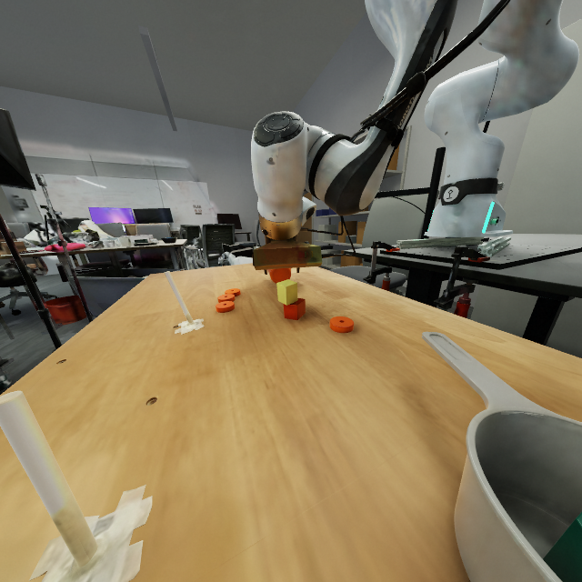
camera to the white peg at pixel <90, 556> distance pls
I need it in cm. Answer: 9.3 cm
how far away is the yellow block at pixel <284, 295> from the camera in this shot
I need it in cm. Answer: 31.8 cm
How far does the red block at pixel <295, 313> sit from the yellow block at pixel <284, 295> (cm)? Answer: 3.7 cm
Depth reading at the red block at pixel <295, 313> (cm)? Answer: 32.6 cm
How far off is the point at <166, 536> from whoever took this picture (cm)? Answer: 10.4 cm
